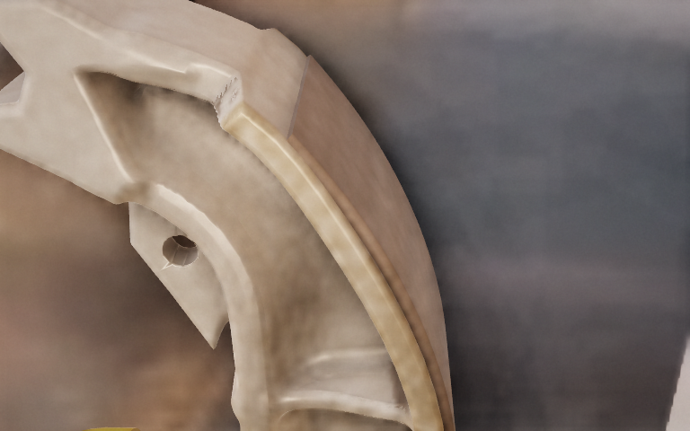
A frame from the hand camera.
### How far across, left or right, is the point at (557, 105) from the jaws? Reply in plain English.
Around 0.022 m to the right.

### the move, not forward, that aims the claw at the point at (319, 9)? Reply in plain English.
0.006 m to the left and 0.049 m up should do it.

### Tell me the sideways distance I'd have to cover to line up with the point at (642, 374). Reply in plain English.
It comes to 0.039 m to the right.

